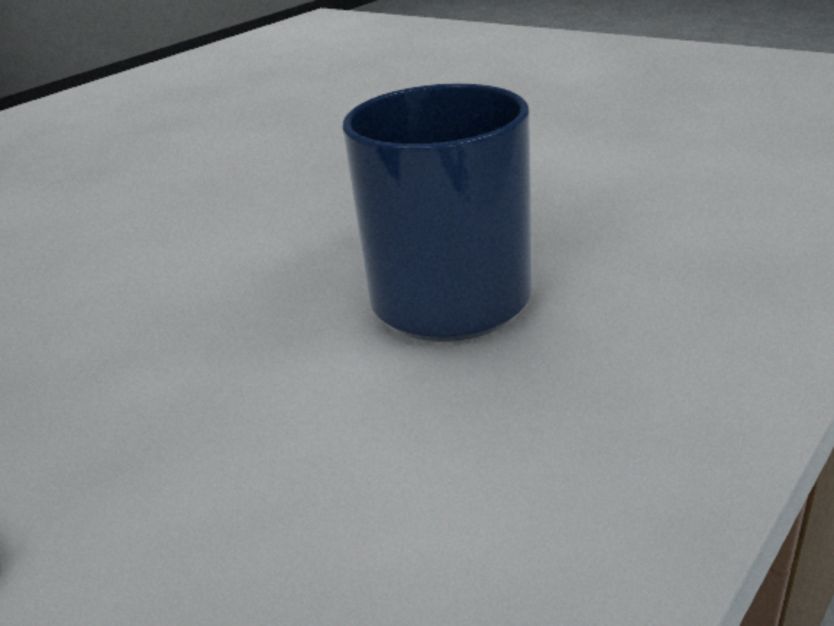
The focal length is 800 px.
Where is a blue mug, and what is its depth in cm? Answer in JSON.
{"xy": [437, 192], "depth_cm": 31.7}
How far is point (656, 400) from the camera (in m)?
0.315
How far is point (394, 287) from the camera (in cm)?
35.0
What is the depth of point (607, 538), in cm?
25.9
